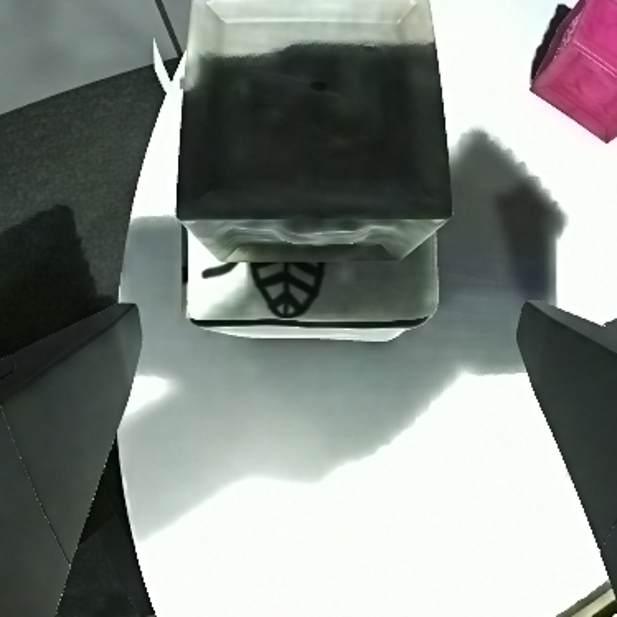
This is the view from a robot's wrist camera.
Prompt: camera to the surface at [601, 350] distance pls
Response: The distance from the camera to the surface at [601, 350] comes out to 82 mm.

Prompt: How much distance lies between the grey block at pixel [312, 101] and the surface at [66, 467], point to point?
Response: The straight-line distance between the grey block at pixel [312, 101] and the surface at [66, 467] is 83 mm.

Prompt: How much distance lies between the surface at [601, 350] and the surface at [528, 18], point to point?
Response: The straight-line distance between the surface at [601, 350] and the surface at [528, 18] is 244 mm.

Prompt: Which object lies further away from the lens, the grey block at pixel [312, 101] or the surface at [66, 467]?
Response: Of the grey block at pixel [312, 101] and the surface at [66, 467], the one with the larger depth is the grey block at pixel [312, 101].

Prompt: Camera distance of the surface at [546, 5]?
Response: Judging by eye, the surface at [546, 5] is 243 mm from the camera.

